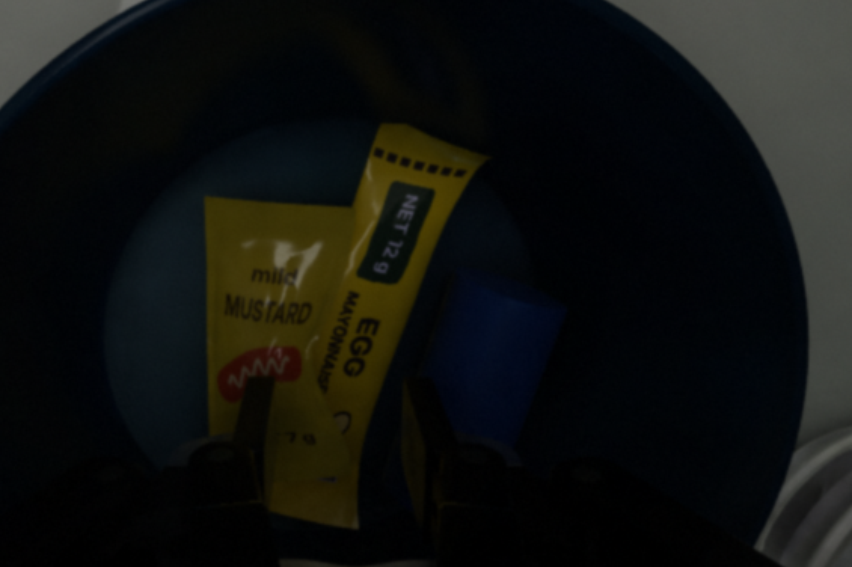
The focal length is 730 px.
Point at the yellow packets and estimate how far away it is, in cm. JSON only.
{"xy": [344, 350], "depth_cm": 19.1}
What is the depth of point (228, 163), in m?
0.18
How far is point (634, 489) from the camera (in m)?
0.12
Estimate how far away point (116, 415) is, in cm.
19.1
